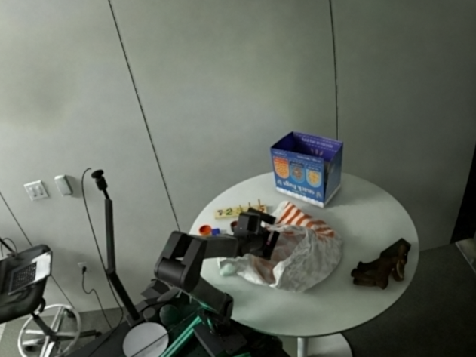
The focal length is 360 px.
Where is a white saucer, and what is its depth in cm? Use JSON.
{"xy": [132, 343], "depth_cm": 121.7}
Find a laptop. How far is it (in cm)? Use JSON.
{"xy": [38, 272], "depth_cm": 192.7}
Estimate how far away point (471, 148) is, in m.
1.87
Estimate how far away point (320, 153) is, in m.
1.48
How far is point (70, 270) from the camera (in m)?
2.41
